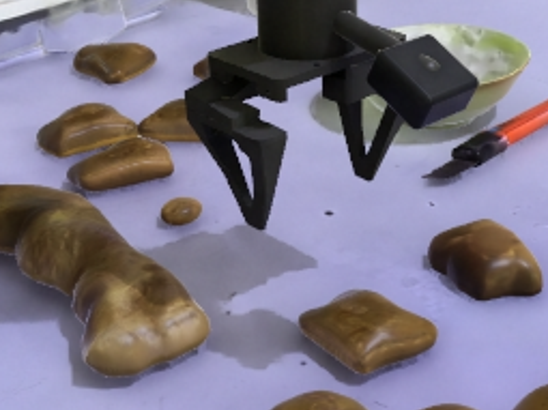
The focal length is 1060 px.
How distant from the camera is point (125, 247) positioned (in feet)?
2.233

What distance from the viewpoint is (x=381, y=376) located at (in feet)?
1.991

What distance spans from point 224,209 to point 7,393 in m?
0.246

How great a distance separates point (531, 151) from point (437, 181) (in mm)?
96

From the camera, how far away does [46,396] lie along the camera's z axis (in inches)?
23.84

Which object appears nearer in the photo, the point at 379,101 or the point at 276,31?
the point at 276,31

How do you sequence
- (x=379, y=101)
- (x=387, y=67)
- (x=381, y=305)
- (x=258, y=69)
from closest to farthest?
(x=387, y=67) → (x=258, y=69) → (x=381, y=305) → (x=379, y=101)

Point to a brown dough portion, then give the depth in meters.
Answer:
[512,267], 0.667 meters

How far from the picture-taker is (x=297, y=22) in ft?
1.892

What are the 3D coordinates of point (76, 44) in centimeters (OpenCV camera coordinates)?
(-20.8, -17.0, 112.7)

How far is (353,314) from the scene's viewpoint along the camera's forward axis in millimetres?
615

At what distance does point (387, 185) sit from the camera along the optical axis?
821mm

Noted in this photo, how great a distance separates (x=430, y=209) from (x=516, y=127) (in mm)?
136

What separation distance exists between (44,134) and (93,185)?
0.113 m

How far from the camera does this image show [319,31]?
22.79 inches

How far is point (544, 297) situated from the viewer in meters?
0.672

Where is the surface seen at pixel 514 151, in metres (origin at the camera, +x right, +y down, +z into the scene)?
(0.197, -0.044, 0.865)

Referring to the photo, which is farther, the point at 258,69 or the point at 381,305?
the point at 381,305
